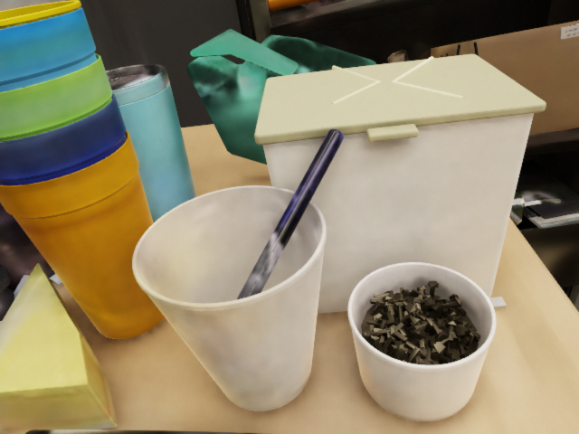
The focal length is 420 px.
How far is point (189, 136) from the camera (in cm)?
66.6
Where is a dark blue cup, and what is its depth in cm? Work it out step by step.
Pixel: (105, 136)
Edges: (53, 130), (71, 172)
Size in pixels = sqrt((71 - 53)^2 + (172 - 130)^2) = 46 px
Real size ≈ 2.6 cm
Distance = focal length * real size / size in pixels = 420 * 2.6 / 46 = 23.7 cm
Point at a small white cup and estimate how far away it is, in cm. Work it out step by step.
Pixel: (418, 304)
Edges: (387, 410), (441, 265)
Size in pixels = sqrt((441 - 387)^2 + (410 - 265)^2) = 155 px
Real size ≈ 9.3 cm
Distance = focal length * real size / size in pixels = 420 * 9.3 / 155 = 25.2 cm
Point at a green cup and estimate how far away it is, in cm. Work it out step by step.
Pixel: (68, 103)
Edges: (43, 81), (61, 126)
Size in pixels = sqrt((61 - 43)^2 + (126 - 81)^2) = 48 px
Real size ≈ 2.4 cm
Distance = focal length * real size / size in pixels = 420 * 2.4 / 48 = 21.0 cm
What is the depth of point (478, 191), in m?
0.256
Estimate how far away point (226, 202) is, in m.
0.264
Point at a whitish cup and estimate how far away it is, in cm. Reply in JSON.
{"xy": [250, 342], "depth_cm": 20.1}
